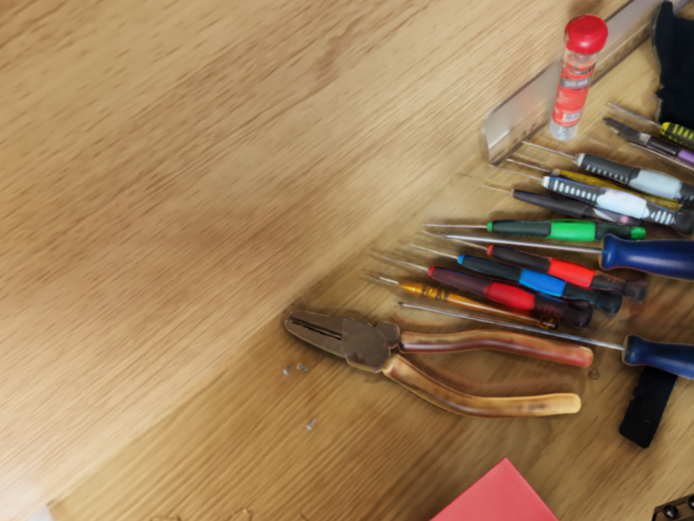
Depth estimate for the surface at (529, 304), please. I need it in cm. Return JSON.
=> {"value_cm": 40.9}
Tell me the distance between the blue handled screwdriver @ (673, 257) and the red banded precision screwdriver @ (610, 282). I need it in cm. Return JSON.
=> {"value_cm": 3.8}
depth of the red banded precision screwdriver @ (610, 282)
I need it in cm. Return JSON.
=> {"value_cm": 40.9}
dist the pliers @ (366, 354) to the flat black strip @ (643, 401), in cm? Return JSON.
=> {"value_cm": 15.7}
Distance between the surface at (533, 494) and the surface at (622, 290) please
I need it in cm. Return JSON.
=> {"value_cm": 18.0}
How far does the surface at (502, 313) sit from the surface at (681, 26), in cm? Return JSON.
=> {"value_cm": 25.8}
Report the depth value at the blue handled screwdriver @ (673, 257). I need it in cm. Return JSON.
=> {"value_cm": 40.1}
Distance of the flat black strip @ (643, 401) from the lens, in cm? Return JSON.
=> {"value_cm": 38.4}
